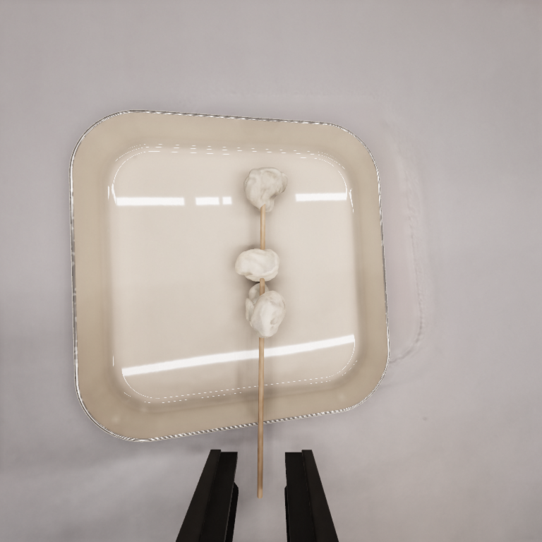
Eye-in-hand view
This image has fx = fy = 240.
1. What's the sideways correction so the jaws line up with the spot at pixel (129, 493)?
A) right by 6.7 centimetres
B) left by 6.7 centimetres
B)
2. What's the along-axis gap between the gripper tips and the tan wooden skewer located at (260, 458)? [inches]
0.2 inches
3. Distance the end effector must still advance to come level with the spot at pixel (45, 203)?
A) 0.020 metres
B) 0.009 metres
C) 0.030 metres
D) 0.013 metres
C)
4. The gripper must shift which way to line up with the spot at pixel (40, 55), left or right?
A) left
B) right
A)
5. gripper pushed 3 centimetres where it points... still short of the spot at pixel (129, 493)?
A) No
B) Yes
A)
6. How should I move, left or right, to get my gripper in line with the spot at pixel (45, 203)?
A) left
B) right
A)
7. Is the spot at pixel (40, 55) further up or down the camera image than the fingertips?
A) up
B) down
A)
